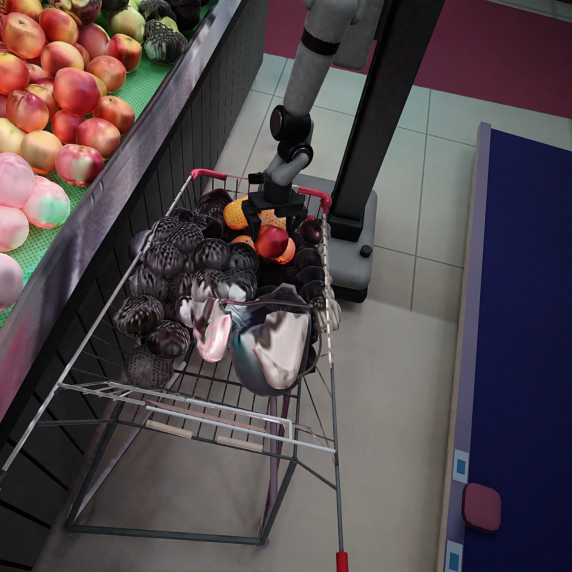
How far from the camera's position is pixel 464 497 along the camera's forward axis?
4.555ft

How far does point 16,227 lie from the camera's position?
782 mm

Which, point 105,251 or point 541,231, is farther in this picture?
point 541,231

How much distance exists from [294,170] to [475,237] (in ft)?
4.035

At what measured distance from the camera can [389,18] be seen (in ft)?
3.871

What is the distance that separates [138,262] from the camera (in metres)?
1.077

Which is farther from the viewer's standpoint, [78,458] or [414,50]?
[78,458]

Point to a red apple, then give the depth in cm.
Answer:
[265, 242], 104.6 cm

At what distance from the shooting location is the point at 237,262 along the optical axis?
41.98 inches

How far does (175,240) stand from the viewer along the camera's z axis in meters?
1.037

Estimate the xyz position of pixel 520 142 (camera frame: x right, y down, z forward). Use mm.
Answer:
(1106, -678, 2342)

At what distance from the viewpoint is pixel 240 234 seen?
126.8 centimetres

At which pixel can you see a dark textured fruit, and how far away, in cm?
(158, 49), 108.6 cm

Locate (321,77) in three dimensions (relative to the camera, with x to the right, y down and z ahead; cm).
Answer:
(5.9, -35.2, 83.7)

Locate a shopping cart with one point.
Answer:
(85,505)

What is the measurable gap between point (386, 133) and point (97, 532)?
133.9cm

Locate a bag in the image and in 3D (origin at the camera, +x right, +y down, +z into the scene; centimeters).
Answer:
[256, 335], at (-5.9, 9.9, 98.3)

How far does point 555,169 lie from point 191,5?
182.8cm

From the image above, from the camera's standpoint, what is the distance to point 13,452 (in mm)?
746

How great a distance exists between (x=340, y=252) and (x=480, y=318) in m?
0.546

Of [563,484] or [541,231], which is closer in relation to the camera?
[563,484]
